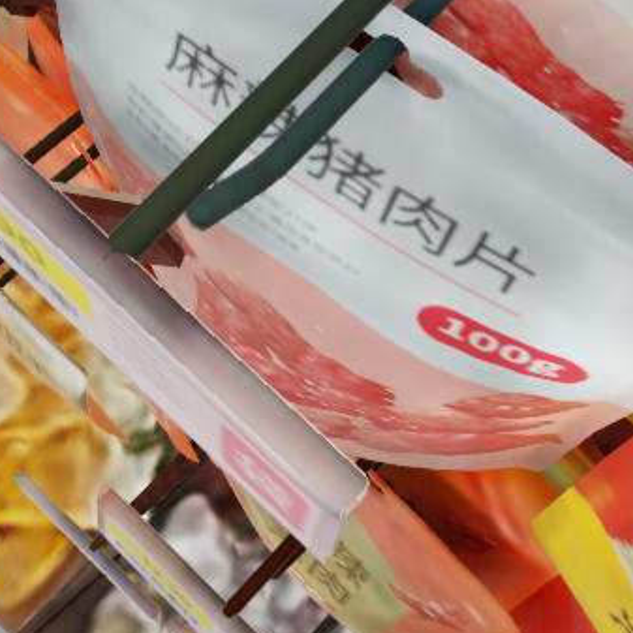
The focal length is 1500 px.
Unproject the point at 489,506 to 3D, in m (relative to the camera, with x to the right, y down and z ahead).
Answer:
(0.066, 0.072, 0.580)

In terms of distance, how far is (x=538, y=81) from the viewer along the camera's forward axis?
1.347 feet

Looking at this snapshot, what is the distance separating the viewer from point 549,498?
0.543 m

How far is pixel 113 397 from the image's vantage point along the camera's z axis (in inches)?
49.88

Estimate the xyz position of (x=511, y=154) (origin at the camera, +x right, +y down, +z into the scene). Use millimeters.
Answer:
(35, -29, 264)

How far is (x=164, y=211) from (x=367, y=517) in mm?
371

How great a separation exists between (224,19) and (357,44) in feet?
1.204

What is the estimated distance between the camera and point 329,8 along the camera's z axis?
0.261 metres

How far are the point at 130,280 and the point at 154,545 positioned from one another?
0.968 ft

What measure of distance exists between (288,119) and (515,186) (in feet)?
0.166

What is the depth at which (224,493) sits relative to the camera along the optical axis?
1.233 metres

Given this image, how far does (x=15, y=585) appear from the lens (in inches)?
47.06

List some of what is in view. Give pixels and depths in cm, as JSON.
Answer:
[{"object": "snack rack", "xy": [260, 108], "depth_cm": 22.0}]

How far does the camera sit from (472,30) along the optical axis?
41.0 centimetres

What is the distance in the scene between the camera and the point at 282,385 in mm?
416
